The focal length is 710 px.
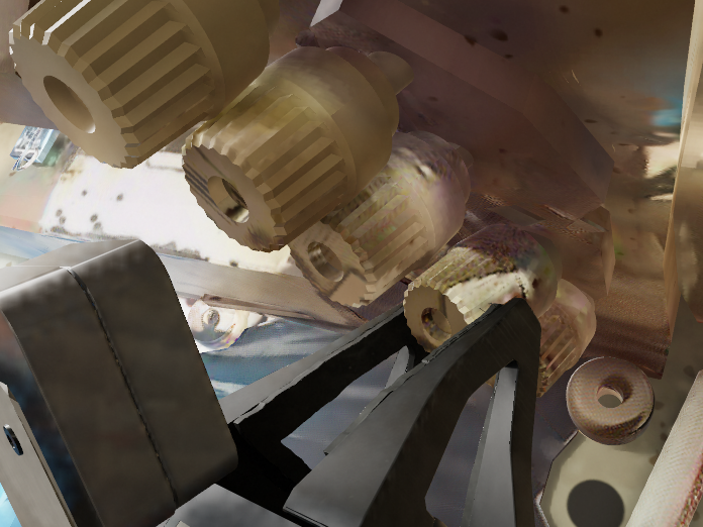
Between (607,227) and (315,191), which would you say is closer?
(315,191)

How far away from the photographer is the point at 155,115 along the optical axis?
0.333 feet

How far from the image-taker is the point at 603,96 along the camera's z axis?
0.16 metres

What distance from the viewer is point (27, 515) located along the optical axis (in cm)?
12.5

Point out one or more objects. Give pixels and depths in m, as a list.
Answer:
- tan ribbed knob (271, 146): 0.118 m
- white cylindrical rod (697, 454): 0.313 m

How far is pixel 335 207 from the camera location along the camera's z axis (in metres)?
0.14

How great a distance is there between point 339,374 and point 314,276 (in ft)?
0.12

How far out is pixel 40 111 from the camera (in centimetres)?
16.9

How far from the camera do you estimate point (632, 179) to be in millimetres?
202

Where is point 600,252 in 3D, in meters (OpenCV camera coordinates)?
(0.068, -0.003, 0.194)

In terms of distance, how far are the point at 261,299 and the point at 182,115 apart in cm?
28.1

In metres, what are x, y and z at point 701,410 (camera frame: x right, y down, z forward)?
(0.158, 0.066, 0.320)

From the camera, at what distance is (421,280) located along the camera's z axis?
0.18 metres

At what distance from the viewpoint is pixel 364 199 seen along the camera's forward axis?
0.14m

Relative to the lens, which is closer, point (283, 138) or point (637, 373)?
point (283, 138)

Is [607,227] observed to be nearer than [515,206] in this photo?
No

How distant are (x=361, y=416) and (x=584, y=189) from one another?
0.08 meters

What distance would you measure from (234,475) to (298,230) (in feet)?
0.23
